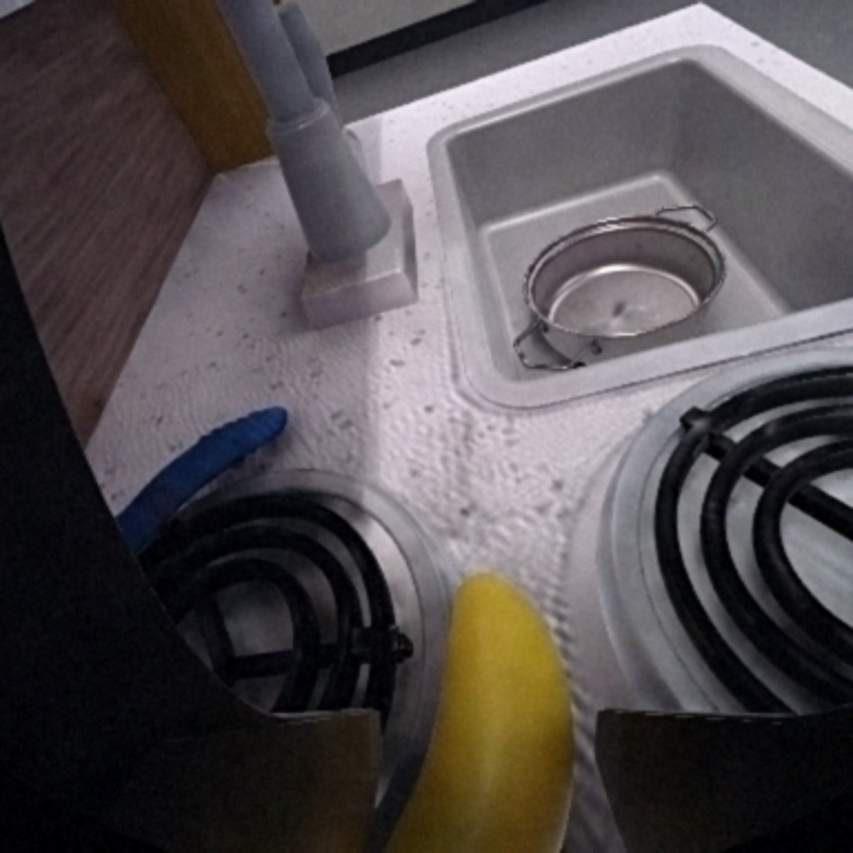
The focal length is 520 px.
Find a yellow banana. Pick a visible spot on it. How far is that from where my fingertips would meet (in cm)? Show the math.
Where the fingertips would meet: at (488, 730), depth ≈ 10.9 cm
Yellow banana: at (514, 685), depth ≈ 10.2 cm
Ahead = object depth - fingertip depth = 10.2 - 10.9 = -0.7 cm
Right of the fingertips ≈ 0.4 cm
Down from the fingertips ≈ -1.3 cm
Straight-line distance = √(ahead² + right² + down²) = √((-0.7)² + 0.4² + (-1.3)²) = 1.5 cm
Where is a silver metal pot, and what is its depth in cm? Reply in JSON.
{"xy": [596, 307], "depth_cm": 30.0}
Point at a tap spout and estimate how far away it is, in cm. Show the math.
Position in the image: (274, 67)
Opposite edges: (246, 63), (290, 42)
Size in the image = √((290 - 246)² + (63 - 42)²) = 49 px
Actual size ≈ 1.9 cm
Depth = focal length · actual size / size in the image = 520 · 1.9 / 49 = 20.2 cm
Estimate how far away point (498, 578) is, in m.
0.13
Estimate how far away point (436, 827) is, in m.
0.09
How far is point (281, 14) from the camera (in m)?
0.23
